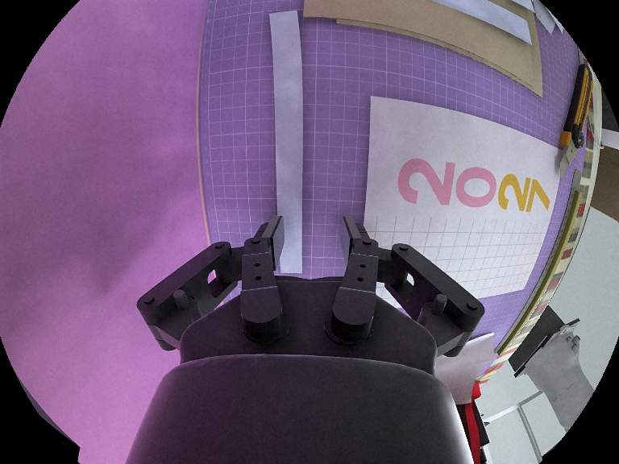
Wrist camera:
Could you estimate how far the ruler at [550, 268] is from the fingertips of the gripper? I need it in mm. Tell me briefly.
Something like 343 mm.

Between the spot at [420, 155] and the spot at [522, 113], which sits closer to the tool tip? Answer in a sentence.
The spot at [420, 155], it's closer.

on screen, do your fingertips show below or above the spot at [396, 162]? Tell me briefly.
In the picture, the fingertips are below the spot at [396, 162].

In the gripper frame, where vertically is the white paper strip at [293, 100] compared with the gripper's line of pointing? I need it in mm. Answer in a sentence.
Nudge it 89 mm up.

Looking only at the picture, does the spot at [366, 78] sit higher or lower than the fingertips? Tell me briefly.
The spot at [366, 78] is higher in the picture.

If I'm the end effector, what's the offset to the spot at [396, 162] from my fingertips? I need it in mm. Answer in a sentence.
It needs 61 mm right, 48 mm up and 20 mm forward.

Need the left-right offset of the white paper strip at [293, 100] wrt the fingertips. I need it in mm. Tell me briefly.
For the white paper strip at [293, 100]: 13 mm left.

